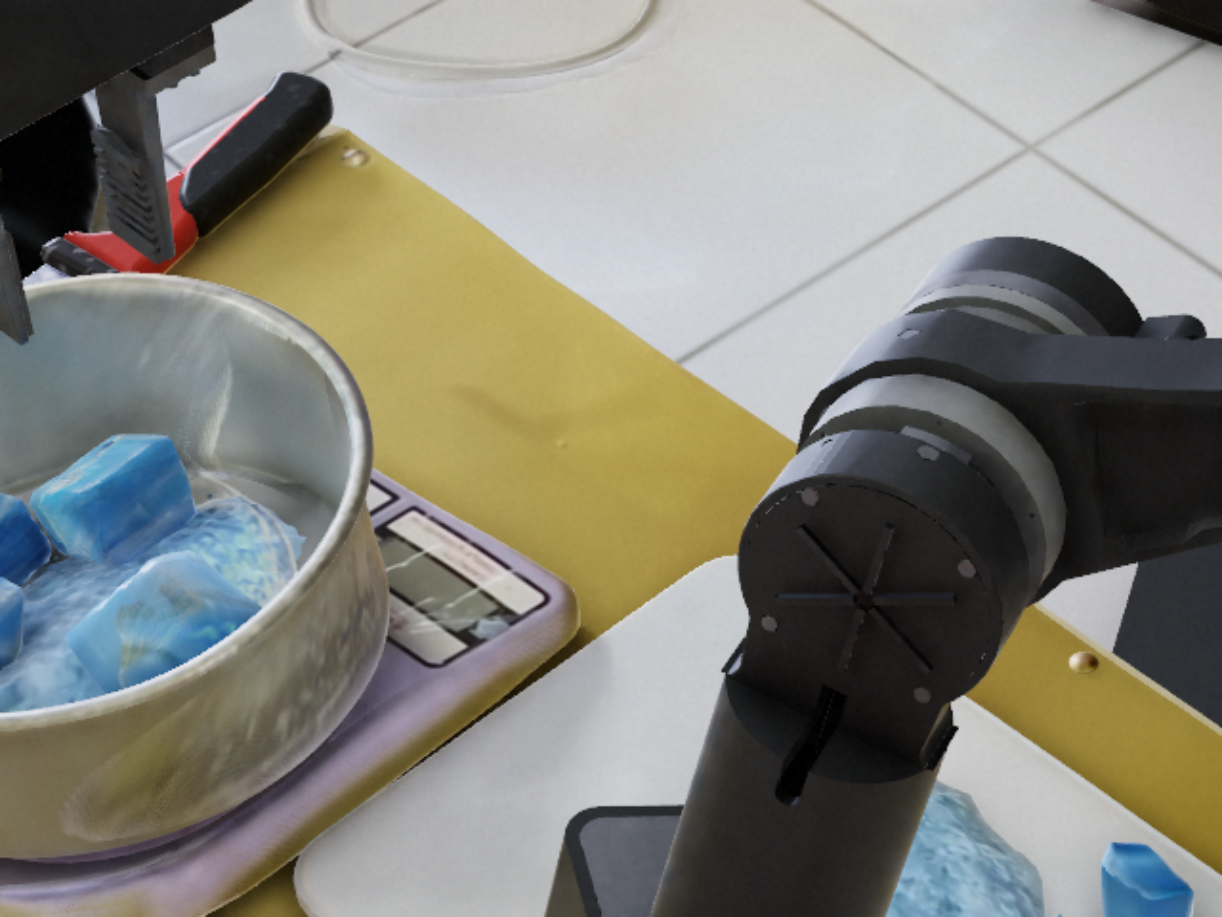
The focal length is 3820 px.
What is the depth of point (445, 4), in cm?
190.6
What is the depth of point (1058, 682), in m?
1.209
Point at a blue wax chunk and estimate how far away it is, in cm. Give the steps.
Location: (104, 512)
Edges: (55, 546), (179, 459)
Apparent span = sqrt((179 - 55)**2 + (546 - 459)**2) = 151 px
Real span ~ 4.9 cm
Distance from the camera = focal length * real span / apparent span = 3820 * 4.9 / 151 = 124.0 cm
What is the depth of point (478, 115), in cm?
184.0
